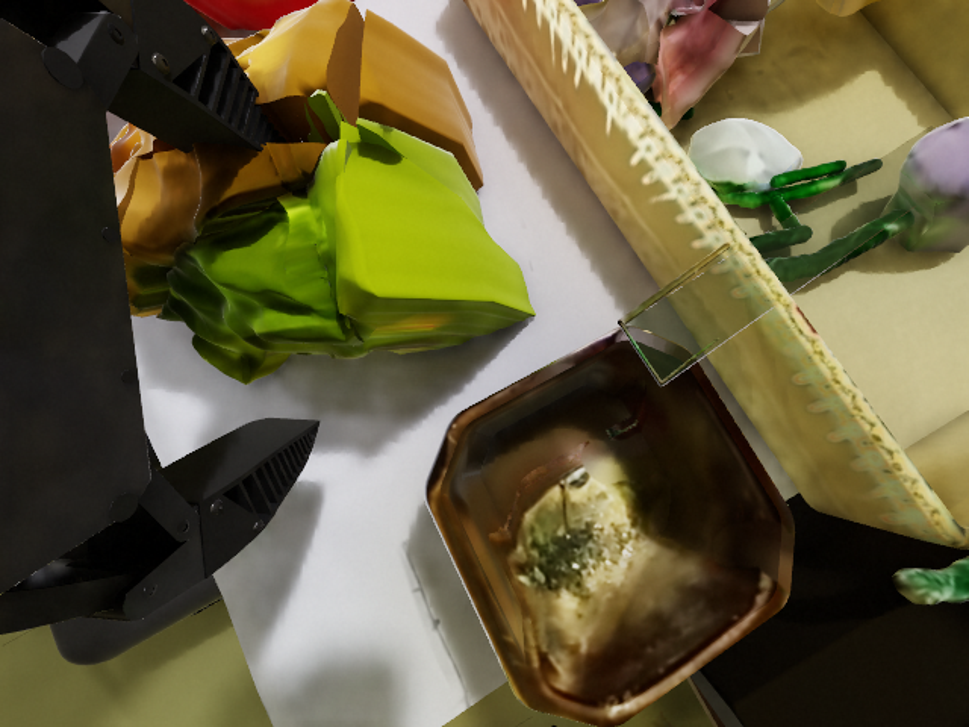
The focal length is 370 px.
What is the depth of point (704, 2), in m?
0.177
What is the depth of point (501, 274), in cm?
18.3
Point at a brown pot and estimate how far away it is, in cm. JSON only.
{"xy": [623, 594], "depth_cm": 17.6}
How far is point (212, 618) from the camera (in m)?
0.733
